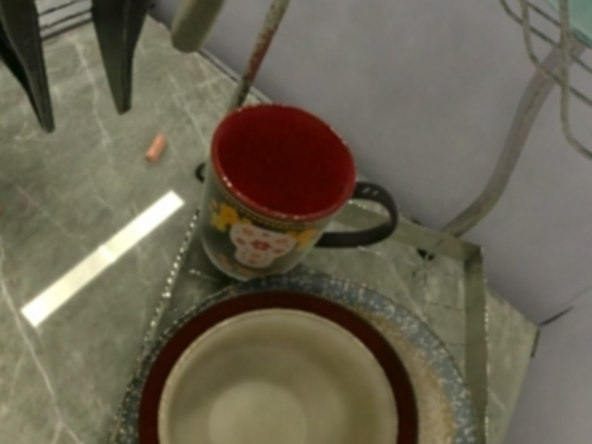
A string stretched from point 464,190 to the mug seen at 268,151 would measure 0.25 meters.
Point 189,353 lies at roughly 0.23 meters from the camera.
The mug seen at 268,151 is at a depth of 0.36 meters.
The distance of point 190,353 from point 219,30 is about 0.45 meters.
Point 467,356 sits 0.39 meters from the camera.
